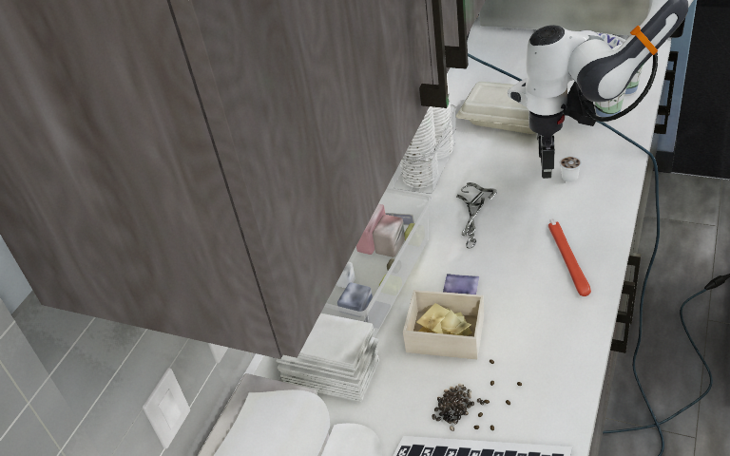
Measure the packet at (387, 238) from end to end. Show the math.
Real size: about 9.0 cm
Endpoints: (384, 255), (392, 215)
Apparent size = sqrt((392 - 384)^2 + (255 - 215)^2) = 41 px
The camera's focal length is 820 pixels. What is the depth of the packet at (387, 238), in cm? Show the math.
Depth = focal length * real size / apparent size = 820 * 9.0 / 41 = 180.0 cm
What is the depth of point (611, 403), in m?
2.47
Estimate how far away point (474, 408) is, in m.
1.51
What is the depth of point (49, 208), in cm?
83.5
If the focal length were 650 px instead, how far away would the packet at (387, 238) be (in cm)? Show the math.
Depth = focal length * real size / apparent size = 650 * 9.0 / 41 = 142.7 cm
